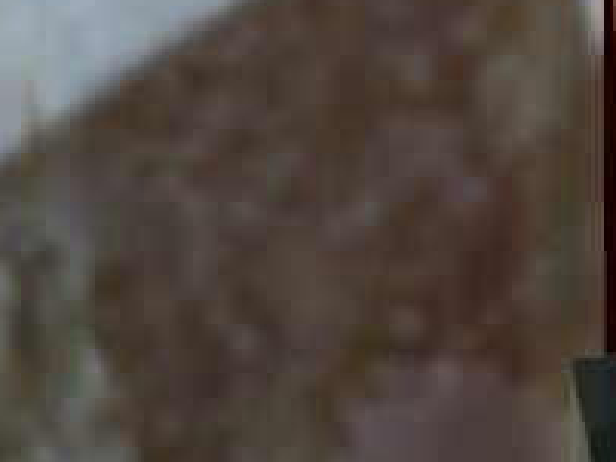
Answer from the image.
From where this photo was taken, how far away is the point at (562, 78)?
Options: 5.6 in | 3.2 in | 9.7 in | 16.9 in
9.7 in
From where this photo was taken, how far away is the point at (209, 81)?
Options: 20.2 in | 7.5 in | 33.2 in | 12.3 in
7.5 in
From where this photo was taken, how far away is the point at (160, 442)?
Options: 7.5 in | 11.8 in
7.5 in
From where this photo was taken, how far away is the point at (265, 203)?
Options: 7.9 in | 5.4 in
7.9 in
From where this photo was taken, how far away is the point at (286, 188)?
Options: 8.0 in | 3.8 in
8.0 in
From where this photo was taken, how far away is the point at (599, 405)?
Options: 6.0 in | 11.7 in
6.0 in
